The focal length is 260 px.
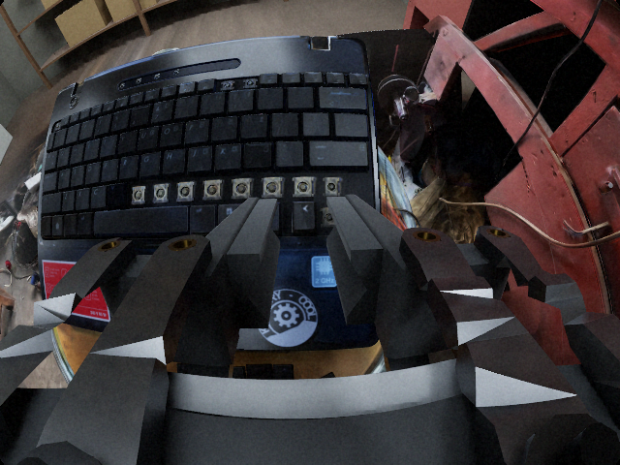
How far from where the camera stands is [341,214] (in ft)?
0.275

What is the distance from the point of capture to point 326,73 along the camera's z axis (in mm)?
147

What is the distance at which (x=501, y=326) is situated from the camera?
24 mm

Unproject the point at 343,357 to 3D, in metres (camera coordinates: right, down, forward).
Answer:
(0.023, 0.086, 0.166)

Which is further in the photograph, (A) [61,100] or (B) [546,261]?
(B) [546,261]

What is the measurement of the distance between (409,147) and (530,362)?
0.628m

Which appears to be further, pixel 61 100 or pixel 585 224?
pixel 585 224

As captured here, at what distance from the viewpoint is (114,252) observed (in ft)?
0.145

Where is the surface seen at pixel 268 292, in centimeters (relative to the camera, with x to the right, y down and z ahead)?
(-1.2, 1.7, 7.4)

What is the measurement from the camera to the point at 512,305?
30.3cm

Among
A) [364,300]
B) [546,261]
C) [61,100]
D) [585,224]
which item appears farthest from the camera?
[546,261]

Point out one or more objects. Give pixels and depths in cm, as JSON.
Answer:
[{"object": "power cord", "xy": [511, 211], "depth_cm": 30.3}, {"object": "black keycap", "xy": [117, 192], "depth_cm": 14.2}]

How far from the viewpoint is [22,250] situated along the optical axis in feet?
2.360

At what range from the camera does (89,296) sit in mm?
143

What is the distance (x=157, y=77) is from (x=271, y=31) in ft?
5.584

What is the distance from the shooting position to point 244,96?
0.145 meters

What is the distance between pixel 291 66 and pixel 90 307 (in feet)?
0.731

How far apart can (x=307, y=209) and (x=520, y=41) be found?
1.464 feet
